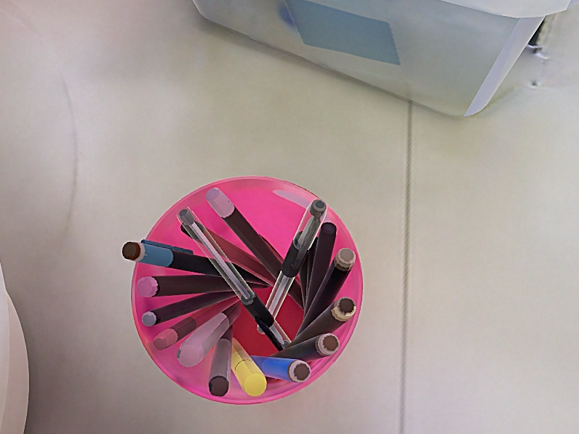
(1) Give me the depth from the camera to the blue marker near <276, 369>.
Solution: ~32.3 centimeters.
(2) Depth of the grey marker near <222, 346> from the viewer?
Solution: ~37.3 centimeters.
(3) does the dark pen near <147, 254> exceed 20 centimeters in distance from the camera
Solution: Yes.
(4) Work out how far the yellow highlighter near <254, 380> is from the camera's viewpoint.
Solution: ~31.5 centimeters.
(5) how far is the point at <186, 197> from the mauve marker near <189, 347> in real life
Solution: ~7.8 centimeters.
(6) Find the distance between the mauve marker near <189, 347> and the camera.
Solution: ~33.7 centimeters.
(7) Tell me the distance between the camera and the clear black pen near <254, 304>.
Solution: ~39.2 centimeters.
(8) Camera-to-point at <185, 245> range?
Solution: ~37.1 centimeters.
